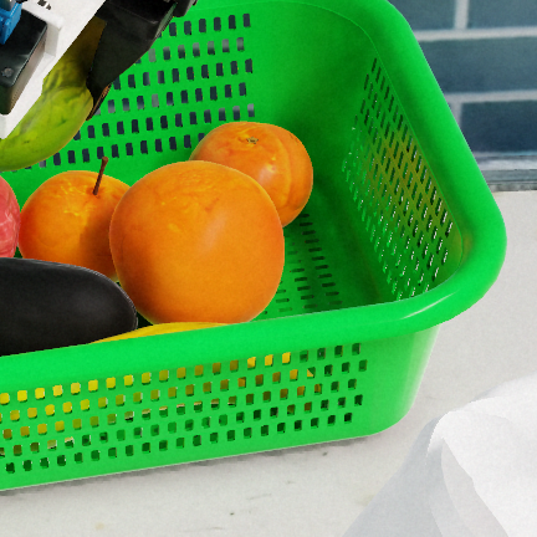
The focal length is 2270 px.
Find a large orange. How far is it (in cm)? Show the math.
Position in the image: (179, 238)
Opposite edges: (109, 242), (284, 242)
Size in the image = 284 − 109 = 175 px
True size ≈ 7.8 cm
Depth = focal length × true size ÷ size in the image = 2270 × 7.8 ÷ 175 = 101.2 cm
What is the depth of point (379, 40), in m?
1.049
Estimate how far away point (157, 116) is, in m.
1.107
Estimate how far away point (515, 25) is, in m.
1.132
